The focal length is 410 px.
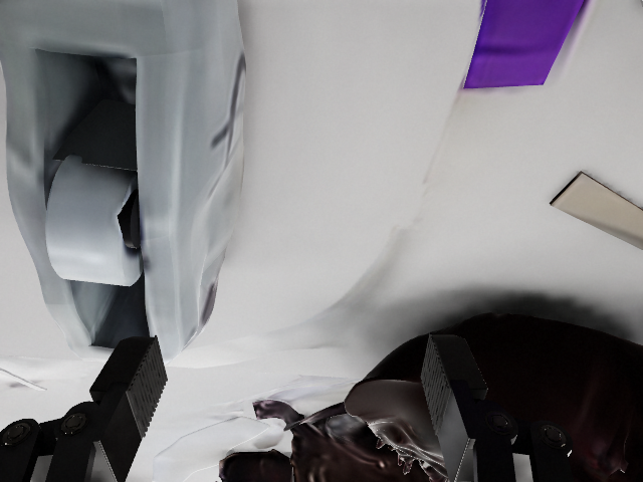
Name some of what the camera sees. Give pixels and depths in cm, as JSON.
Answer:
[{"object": "white tape roll", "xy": [96, 205], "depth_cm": 13.6}]

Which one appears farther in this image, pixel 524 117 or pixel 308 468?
pixel 308 468

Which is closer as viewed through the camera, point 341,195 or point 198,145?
point 198,145

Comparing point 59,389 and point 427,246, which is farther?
point 59,389

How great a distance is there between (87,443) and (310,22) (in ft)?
0.516

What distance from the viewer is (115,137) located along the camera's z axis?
14.9 centimetres

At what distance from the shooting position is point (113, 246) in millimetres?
140

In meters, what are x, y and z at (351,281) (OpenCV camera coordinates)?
(0.021, 0.029, 0.297)

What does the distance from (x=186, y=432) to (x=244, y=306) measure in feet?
1.557

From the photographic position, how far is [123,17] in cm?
11.4

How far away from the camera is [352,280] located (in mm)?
296

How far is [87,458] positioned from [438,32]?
17.9 centimetres

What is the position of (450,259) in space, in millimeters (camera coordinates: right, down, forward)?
(87, 12, 277)

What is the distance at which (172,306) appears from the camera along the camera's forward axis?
0.567 ft

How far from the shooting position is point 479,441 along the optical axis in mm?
80

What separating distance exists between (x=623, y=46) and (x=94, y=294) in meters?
0.254

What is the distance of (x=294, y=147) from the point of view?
20.9 centimetres

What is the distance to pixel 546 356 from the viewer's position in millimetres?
279
